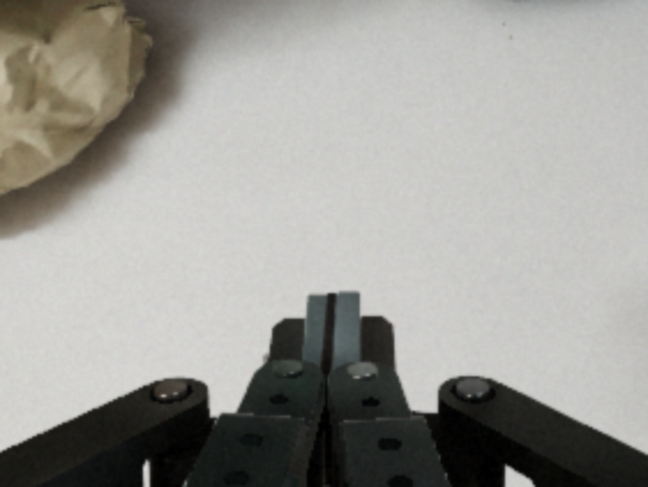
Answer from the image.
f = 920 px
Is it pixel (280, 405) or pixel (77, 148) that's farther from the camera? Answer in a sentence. I'd go with pixel (77, 148).
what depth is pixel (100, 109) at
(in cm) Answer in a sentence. That's 36.2cm.
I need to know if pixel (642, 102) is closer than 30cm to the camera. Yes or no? no
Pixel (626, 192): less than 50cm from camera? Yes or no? yes
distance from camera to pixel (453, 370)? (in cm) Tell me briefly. 35.6cm.
